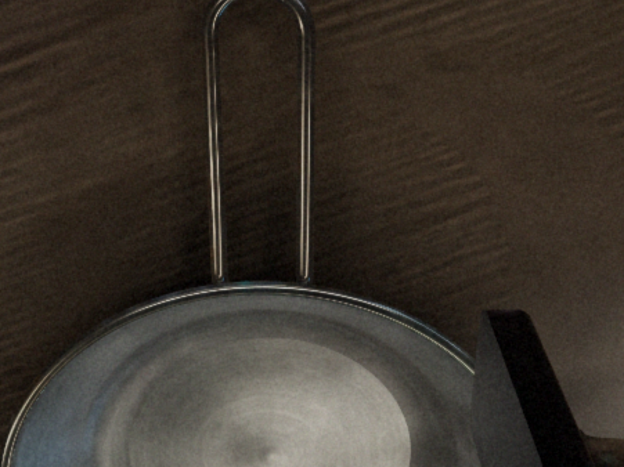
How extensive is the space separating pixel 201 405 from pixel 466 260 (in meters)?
0.082

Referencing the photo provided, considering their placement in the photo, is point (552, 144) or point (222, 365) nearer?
point (552, 144)

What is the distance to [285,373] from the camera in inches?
10.27

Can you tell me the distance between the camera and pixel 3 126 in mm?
230

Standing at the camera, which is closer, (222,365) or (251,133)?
(251,133)

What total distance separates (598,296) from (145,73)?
0.126 meters

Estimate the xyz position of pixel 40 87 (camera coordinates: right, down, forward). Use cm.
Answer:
(-6.2, -3.4, 22.5)

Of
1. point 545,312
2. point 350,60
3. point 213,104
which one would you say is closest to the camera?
point 213,104

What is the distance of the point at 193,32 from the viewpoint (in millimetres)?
220

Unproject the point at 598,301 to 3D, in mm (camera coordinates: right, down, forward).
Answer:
(73, 18, 253)

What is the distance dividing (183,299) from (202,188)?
1.18 inches

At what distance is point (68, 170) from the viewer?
23.5cm

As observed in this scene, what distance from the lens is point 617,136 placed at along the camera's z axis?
0.232 meters

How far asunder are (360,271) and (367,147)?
0.111 ft

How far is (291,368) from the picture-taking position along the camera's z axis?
260mm

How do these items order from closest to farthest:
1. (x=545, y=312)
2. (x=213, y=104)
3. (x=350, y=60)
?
(x=213, y=104), (x=350, y=60), (x=545, y=312)

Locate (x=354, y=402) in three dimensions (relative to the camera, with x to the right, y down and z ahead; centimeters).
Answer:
(1.2, 4.6, 26.5)

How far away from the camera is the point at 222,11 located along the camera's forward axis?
0.194 metres

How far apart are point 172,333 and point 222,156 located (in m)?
0.062

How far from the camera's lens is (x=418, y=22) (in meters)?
0.219

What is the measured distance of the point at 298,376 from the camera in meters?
0.261

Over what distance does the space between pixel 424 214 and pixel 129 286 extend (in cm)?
7.7

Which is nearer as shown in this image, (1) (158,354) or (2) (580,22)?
(2) (580,22)
